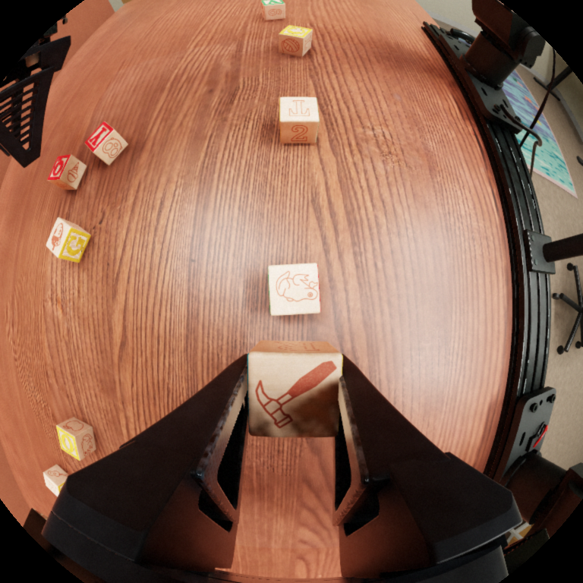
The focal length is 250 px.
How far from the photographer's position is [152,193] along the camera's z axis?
0.179 meters

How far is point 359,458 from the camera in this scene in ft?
0.123

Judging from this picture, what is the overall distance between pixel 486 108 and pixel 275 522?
0.483 m

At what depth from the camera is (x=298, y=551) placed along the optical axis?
15.6 centimetres

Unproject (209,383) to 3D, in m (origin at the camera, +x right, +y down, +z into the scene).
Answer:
(-0.024, 0.027, 0.065)

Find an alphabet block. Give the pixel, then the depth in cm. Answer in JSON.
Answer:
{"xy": [275, 12], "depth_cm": 18.5}

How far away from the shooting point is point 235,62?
0.628 ft

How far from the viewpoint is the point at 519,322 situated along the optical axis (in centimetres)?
16.8

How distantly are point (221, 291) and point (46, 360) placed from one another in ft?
0.756

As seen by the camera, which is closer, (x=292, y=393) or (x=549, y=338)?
(x=292, y=393)

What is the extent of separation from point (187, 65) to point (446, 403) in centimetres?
45.7

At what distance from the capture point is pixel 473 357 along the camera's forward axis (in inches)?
6.76

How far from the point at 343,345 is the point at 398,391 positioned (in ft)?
0.201

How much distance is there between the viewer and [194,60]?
192 millimetres

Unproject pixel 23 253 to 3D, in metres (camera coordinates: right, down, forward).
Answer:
(-0.339, -0.047, 0.175)

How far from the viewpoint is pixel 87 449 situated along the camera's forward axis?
0.147 m

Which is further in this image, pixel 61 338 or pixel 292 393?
pixel 61 338

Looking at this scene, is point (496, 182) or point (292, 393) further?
point (496, 182)
